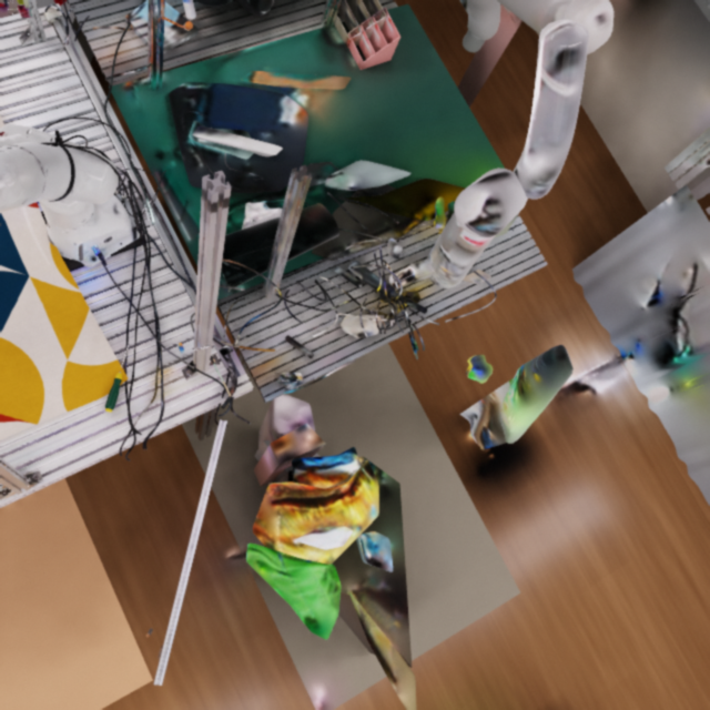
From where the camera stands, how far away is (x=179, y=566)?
7.835 feet

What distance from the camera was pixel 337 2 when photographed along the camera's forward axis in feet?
7.108

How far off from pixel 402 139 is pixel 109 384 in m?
1.103

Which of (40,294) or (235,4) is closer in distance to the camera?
(40,294)

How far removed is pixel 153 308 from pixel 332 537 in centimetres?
74.6

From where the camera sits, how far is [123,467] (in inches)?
95.96

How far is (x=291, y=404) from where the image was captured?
6.904 feet

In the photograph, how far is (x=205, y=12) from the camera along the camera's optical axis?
219.0 centimetres

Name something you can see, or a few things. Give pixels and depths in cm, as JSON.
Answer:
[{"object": "dark rounded slab", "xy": [279, 112], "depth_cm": 213.1}, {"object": "long tan strip", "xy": [263, 75], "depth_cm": 215.6}]

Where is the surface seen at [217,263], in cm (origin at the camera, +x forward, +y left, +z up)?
(123.9, 22.8, 15.2)

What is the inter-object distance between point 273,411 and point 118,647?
2.941 ft

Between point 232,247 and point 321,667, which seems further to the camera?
point 321,667

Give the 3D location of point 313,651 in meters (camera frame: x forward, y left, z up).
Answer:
(2.399, 0.134, -0.954)

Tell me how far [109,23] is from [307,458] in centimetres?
134.5

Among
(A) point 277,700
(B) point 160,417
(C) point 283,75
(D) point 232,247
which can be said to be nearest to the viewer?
(B) point 160,417

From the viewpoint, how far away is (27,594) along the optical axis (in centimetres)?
226.4

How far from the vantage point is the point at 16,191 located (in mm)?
1286

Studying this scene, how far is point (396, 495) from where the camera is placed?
2131 mm
